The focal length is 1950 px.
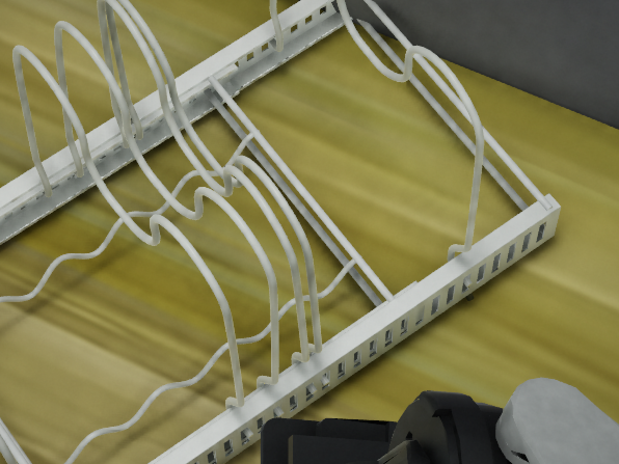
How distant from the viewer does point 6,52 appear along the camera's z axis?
1.095m

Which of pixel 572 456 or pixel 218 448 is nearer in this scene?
pixel 572 456

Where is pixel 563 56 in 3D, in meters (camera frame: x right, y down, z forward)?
(0.134, -0.092, 1.028)

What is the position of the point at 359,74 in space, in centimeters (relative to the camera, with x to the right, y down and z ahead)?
(2.8, -8.8, 109.0)

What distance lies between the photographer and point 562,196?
105.6 centimetres

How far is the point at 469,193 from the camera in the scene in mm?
1057

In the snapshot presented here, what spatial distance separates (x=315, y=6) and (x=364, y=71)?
5.2cm

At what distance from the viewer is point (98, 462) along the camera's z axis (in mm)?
987

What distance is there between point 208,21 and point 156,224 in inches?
10.74

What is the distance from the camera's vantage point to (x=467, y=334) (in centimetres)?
102.0

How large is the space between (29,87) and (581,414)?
57.1cm

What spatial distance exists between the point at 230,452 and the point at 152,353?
7.0 cm

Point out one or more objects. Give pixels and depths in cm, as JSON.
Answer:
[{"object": "white wire rack", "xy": [245, 426], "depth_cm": 96.0}]

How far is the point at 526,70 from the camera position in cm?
105.7

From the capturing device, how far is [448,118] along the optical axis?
1065 mm

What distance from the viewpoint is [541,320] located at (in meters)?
1.023

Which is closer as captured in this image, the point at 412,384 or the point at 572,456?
the point at 572,456

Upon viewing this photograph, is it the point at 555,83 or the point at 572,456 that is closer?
the point at 572,456
